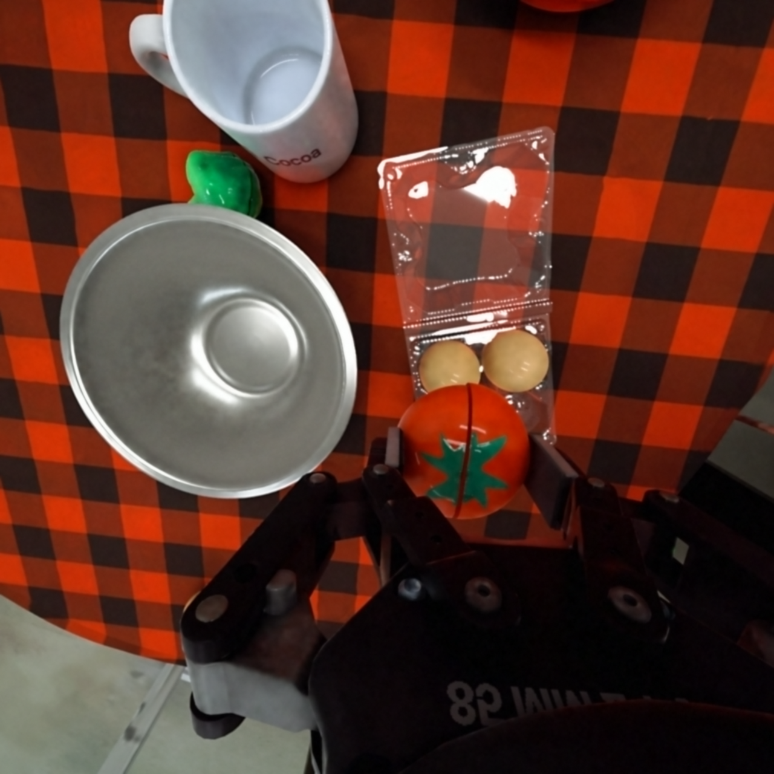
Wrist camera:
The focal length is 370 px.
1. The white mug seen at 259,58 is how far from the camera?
~24.5 cm
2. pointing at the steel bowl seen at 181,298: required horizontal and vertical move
left 20.2 cm, up 5.9 cm
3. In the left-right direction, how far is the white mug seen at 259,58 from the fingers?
left 12.3 cm
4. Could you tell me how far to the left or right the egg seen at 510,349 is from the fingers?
right 4.7 cm
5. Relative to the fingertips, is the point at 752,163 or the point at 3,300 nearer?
the point at 752,163
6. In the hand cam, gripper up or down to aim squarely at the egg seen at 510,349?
up
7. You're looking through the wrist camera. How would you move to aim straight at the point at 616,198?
right 13.0 cm, up 13.0 cm
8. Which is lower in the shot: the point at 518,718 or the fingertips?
the point at 518,718
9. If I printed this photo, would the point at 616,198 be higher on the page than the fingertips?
yes
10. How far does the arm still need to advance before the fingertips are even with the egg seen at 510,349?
~9.3 cm
